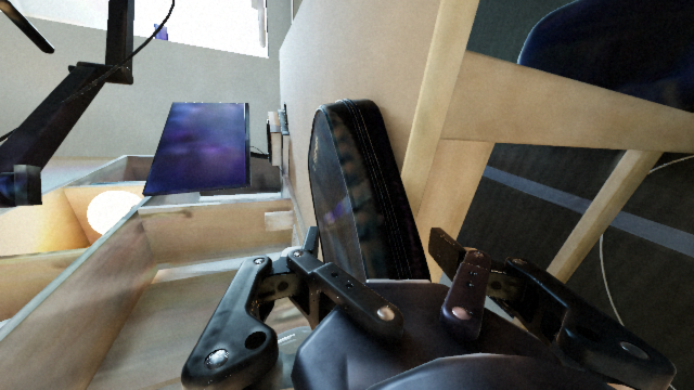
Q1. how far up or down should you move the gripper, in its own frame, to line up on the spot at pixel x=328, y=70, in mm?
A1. up 177 mm

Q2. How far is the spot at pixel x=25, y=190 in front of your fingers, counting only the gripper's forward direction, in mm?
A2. approx. 48 mm

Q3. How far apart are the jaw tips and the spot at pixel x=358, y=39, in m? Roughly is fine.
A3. approx. 0.20 m

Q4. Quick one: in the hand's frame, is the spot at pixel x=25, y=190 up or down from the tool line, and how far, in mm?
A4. up 27 mm

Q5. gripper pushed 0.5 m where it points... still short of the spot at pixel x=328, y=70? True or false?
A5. false

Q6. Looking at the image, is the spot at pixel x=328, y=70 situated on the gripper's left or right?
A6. left

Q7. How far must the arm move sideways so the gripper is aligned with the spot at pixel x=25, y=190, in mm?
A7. left 322 mm

